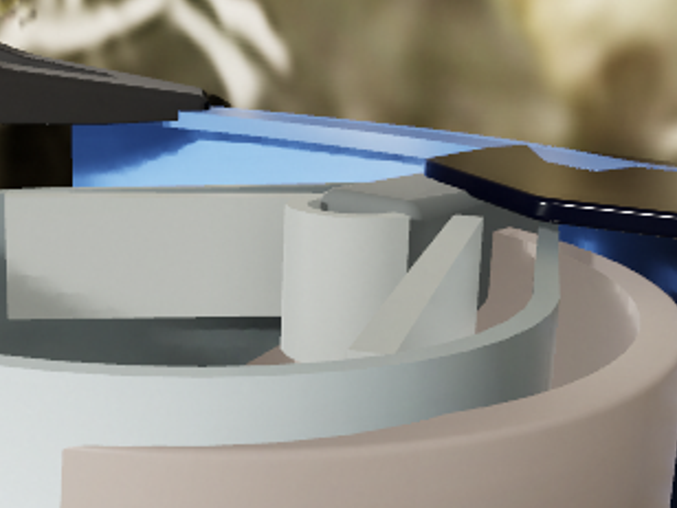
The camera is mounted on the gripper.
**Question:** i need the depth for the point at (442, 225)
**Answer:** Around 13.2 centimeters

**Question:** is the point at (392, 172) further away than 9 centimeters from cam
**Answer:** Yes

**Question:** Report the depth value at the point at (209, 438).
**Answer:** Around 7.6 centimeters

